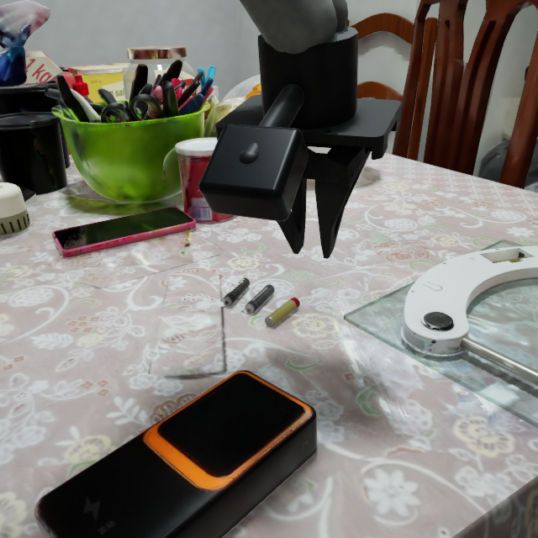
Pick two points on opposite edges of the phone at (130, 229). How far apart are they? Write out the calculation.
True span ≈ 16.9 cm
Edge pixels: (57, 245), (191, 217)
Span in pixels = sqrt((191 - 57)^2 + (245 - 217)^2) = 137 px
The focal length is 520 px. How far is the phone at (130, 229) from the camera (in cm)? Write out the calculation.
Depth = focal length * true span / span in pixels = 520 * 16.9 / 137 = 64.1 cm
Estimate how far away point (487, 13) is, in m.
0.896
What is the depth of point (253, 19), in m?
0.269
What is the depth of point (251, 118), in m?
0.317
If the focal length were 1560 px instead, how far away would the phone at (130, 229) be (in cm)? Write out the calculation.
Depth = focal length * true span / span in pixels = 1560 * 16.9 / 137 = 192.4 cm
